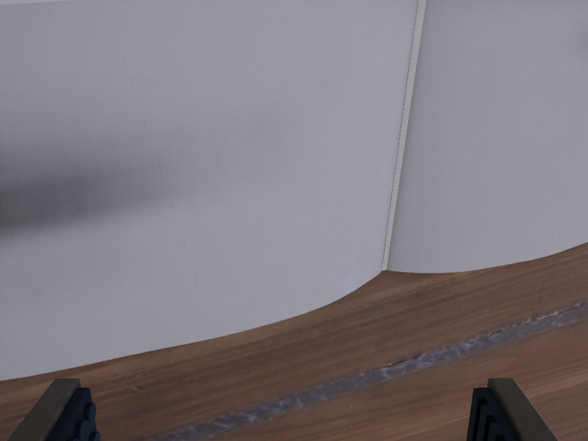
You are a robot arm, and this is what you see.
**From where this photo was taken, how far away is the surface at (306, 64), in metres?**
0.234m

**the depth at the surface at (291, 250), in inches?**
11.1in

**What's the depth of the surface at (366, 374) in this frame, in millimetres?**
400mm

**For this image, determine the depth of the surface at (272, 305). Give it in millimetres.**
298mm

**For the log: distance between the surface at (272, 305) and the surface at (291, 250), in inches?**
1.4in

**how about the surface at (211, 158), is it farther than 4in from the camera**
yes

